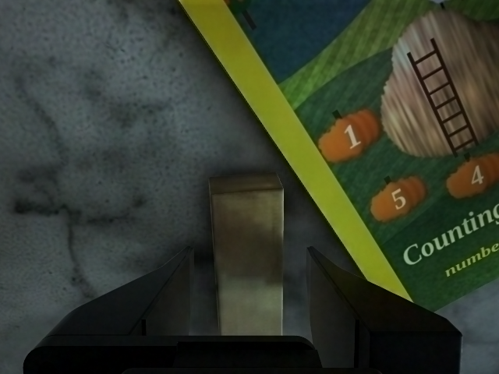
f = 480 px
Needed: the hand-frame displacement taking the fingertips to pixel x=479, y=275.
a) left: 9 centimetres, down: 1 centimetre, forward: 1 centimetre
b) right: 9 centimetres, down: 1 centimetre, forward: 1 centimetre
b) right: 9 centimetres, down: 1 centimetre, forward: 1 centimetre
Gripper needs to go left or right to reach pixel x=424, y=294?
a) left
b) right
b) right
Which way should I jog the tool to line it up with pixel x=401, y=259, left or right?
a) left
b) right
b) right
